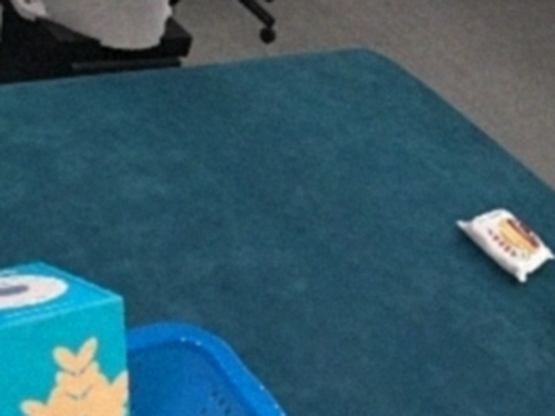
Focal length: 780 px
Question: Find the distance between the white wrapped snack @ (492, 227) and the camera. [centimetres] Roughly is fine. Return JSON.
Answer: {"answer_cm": 88}

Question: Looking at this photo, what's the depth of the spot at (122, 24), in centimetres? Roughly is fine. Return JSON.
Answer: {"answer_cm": 91}

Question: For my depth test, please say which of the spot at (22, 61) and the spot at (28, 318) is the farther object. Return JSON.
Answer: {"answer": "spot at (22, 61)"}

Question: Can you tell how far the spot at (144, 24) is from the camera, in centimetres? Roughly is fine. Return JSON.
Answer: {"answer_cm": 92}

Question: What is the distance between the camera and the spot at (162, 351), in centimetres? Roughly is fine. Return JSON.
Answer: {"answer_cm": 49}

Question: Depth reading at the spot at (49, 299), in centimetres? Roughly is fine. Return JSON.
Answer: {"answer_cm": 24}

